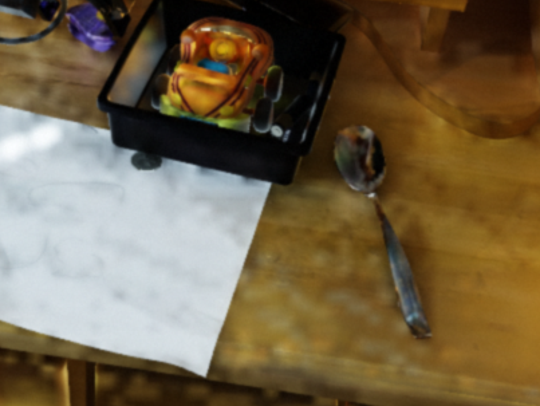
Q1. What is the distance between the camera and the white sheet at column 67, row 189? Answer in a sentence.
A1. The camera sees the white sheet at column 67, row 189 at a depth of 0.825 meters.

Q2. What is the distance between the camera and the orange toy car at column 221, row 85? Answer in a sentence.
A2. The camera sees the orange toy car at column 221, row 85 at a depth of 0.834 meters.

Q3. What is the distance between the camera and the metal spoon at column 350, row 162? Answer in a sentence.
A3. The camera sees the metal spoon at column 350, row 162 at a depth of 0.888 meters.

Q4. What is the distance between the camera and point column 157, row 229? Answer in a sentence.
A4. The camera sees point column 157, row 229 at a depth of 0.809 meters.

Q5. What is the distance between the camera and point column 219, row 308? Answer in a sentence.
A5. The camera sees point column 219, row 308 at a depth of 0.761 meters.

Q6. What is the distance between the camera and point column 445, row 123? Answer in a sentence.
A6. The camera sees point column 445, row 123 at a depth of 0.943 meters.

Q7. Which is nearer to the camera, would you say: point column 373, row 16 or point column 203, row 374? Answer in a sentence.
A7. Looking at point column 373, row 16 and point column 203, row 374, what sits nearer the lens is point column 203, row 374.

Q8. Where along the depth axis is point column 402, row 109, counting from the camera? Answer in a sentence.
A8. Point column 402, row 109 lies at roughly 0.952 meters from the camera.

